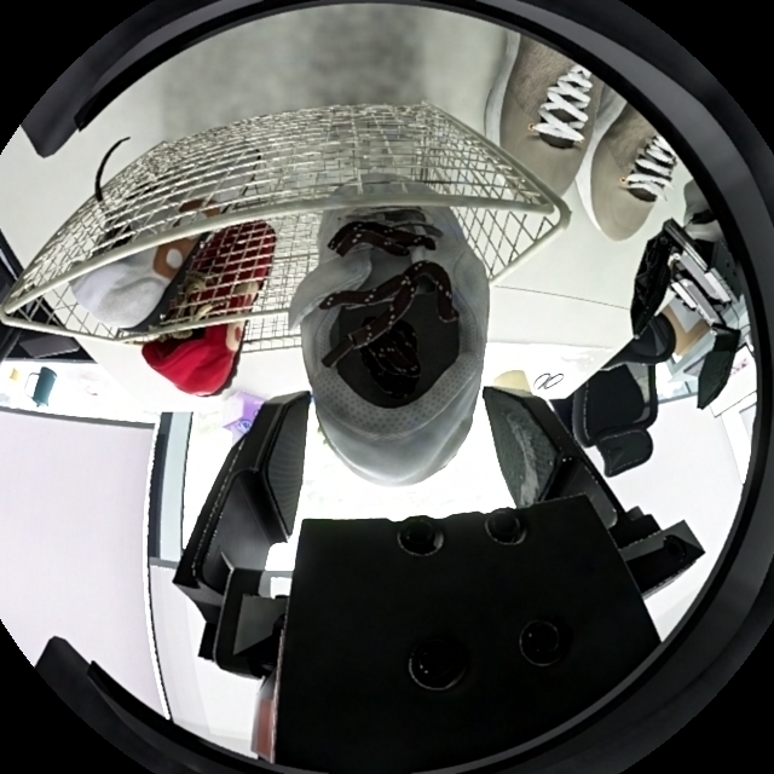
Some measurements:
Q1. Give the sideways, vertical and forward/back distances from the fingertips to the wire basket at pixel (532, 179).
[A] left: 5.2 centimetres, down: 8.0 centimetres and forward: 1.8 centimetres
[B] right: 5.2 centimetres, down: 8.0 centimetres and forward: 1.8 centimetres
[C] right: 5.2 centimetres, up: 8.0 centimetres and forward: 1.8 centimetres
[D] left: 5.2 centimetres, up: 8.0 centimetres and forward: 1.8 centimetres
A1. [C]

